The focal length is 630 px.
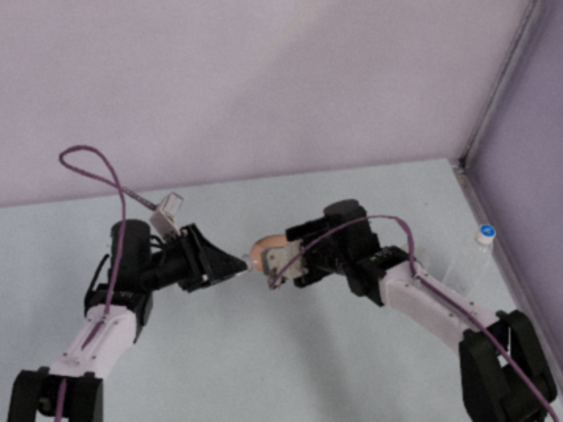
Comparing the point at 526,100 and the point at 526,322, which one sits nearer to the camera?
the point at 526,322

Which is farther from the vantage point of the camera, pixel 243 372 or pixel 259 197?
pixel 259 197

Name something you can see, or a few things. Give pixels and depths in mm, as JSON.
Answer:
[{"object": "clear bottle", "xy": [463, 271], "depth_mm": 1157}]

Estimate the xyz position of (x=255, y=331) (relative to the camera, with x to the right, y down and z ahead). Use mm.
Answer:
(-49, 226, 1186)

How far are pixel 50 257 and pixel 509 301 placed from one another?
91.7cm

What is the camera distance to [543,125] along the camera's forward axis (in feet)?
3.928

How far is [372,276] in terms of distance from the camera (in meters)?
0.891

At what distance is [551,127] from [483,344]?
2.016 feet

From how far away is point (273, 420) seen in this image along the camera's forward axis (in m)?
1.089

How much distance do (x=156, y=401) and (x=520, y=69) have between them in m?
0.935

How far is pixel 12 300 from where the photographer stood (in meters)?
1.193

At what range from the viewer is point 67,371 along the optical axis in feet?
2.324

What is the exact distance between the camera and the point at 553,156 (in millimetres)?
1181

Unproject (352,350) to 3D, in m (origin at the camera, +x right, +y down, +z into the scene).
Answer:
(0.133, 0.259, 1.177)

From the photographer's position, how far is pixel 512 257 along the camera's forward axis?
4.497 feet

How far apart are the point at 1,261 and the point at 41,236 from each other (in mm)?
87

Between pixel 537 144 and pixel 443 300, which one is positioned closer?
pixel 443 300

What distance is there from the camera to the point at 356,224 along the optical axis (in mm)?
938
